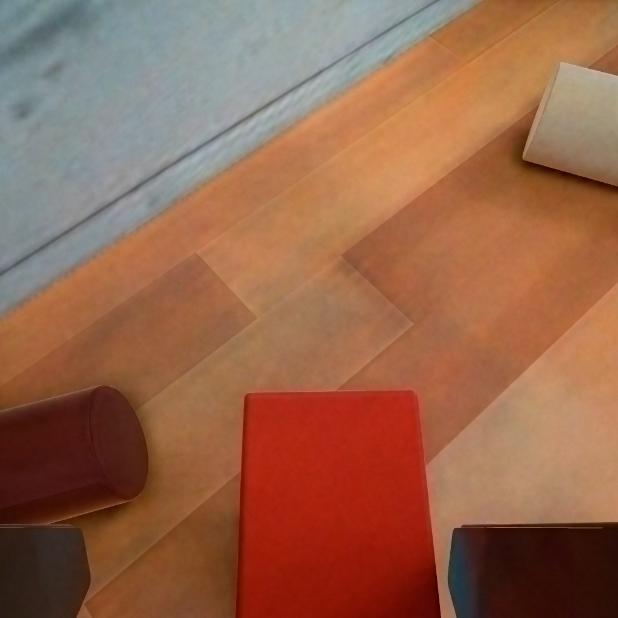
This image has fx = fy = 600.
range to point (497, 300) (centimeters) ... 16.9
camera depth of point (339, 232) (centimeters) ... 18.1
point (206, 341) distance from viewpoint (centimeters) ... 16.5
